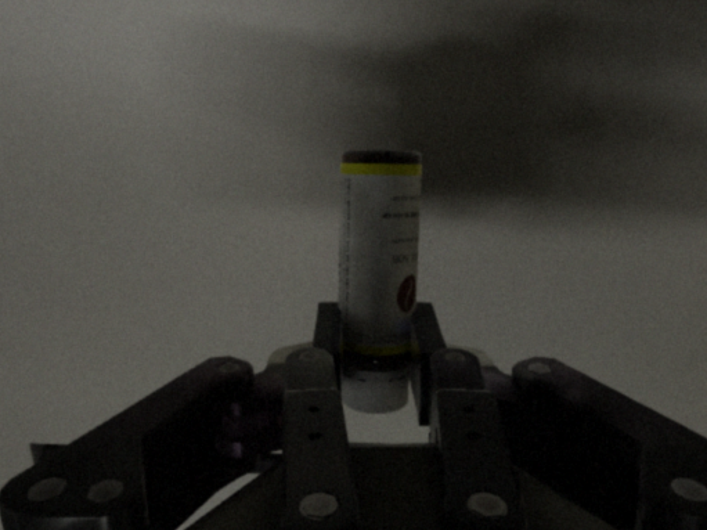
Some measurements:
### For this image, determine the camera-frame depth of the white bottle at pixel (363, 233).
16.9cm

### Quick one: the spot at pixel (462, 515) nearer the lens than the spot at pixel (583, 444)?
Yes

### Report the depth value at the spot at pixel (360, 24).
22.2cm

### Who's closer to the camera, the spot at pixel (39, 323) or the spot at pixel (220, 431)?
The spot at pixel (220, 431)

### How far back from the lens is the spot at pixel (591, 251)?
28.8cm

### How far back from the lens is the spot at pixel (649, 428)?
11.6cm

